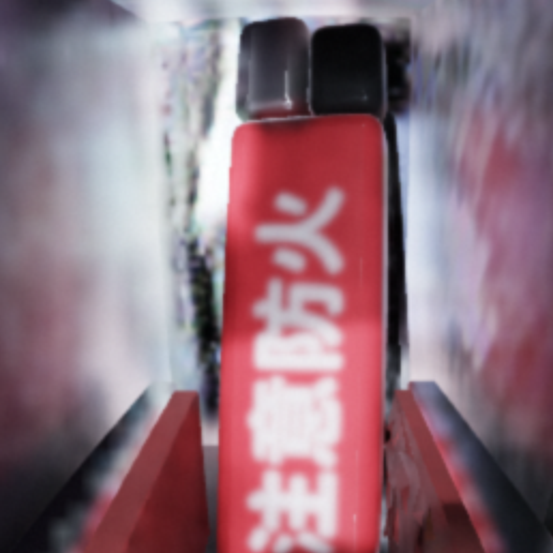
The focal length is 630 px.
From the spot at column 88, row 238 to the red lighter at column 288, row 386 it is 30 millimeters.
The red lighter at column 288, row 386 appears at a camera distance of 76 millimeters.
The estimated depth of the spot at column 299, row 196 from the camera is 81 millimeters.
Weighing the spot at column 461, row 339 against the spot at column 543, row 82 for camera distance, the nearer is the spot at column 543, row 82.
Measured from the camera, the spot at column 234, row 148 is 85 millimeters away.
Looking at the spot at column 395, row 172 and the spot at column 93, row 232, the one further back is the spot at column 395, row 172.
